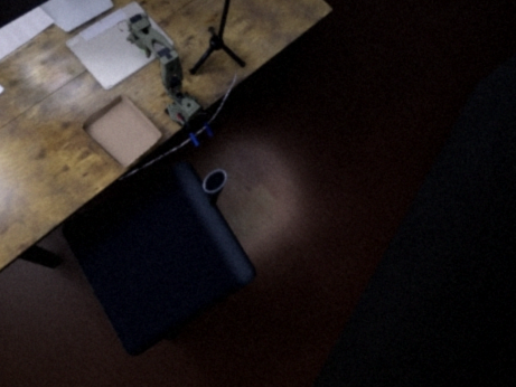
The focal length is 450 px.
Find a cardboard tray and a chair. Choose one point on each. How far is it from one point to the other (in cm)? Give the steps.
Cardboard tray: pixel (108, 129), depth ~ 142.4 cm
Chair: pixel (158, 227), depth ~ 150.1 cm
Difference in the image plane ~ 34.9 cm
Depth difference = 150.1 - 142.4 = 7.7 cm
Total distance = sqrt(difference in the image plane**2 + depth difference**2) = sqrt(34.9**2 + 7.7**2) = 35.7 cm
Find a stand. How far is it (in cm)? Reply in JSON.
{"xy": [219, 45], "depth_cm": 146.7}
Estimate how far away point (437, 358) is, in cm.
116.5
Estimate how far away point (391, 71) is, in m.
2.405
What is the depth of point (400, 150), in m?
2.271
